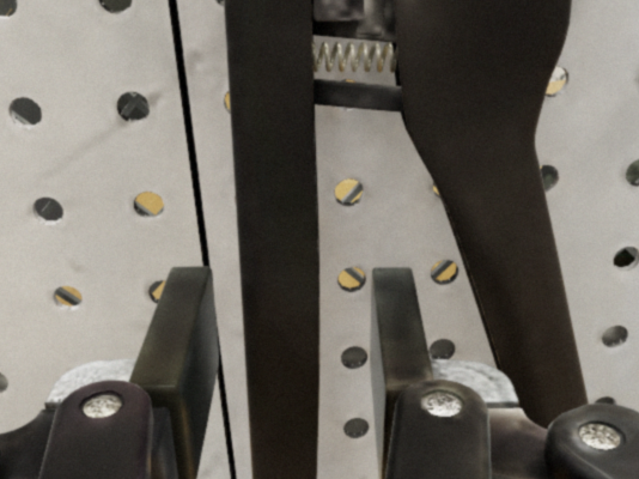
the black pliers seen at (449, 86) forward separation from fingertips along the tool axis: 0.009 m
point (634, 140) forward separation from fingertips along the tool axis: 0.068 m
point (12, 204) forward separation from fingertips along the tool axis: 0.056 m
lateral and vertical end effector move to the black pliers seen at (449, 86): Right 0.027 m; up 0.040 m
